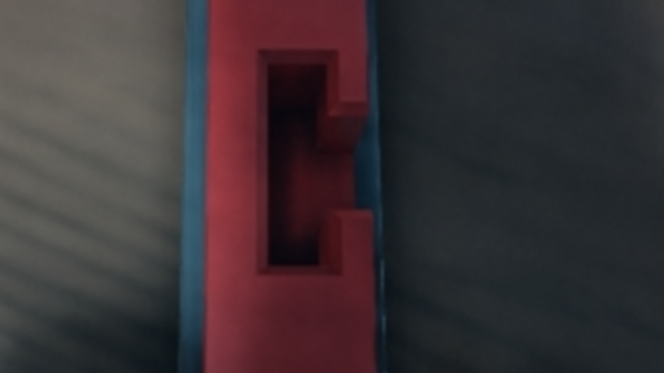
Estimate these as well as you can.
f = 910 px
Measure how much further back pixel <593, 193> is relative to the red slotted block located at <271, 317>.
0.034 m.

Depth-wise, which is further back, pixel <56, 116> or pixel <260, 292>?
Pixel <56, 116>.

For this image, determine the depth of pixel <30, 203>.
0.119 m.

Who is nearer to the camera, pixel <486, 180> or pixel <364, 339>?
Pixel <364, 339>.

